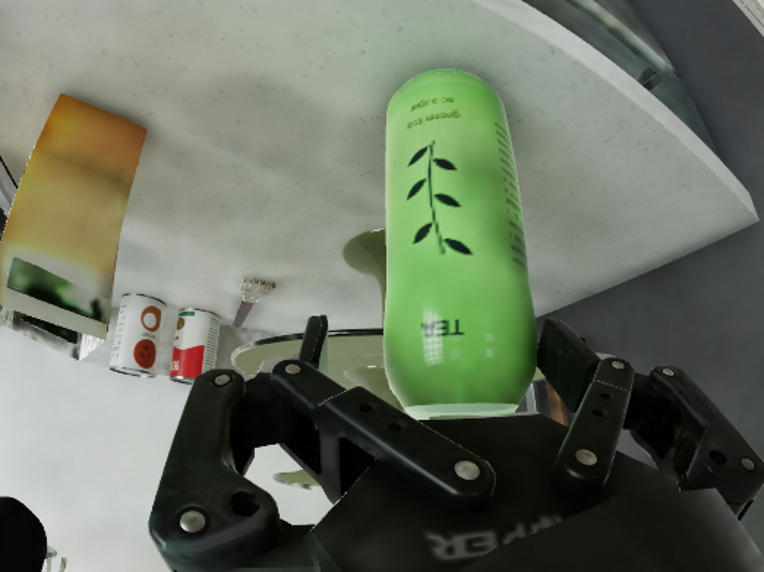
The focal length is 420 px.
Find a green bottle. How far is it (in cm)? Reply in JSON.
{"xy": [488, 307], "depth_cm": 14.5}
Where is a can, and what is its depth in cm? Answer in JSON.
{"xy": [139, 315], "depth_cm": 52.9}
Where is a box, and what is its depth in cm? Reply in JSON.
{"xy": [56, 291], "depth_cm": 17.3}
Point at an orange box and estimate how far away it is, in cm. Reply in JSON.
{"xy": [69, 193], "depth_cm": 18.4}
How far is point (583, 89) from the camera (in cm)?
19.5
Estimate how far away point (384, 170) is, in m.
0.283
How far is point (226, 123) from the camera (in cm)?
23.4
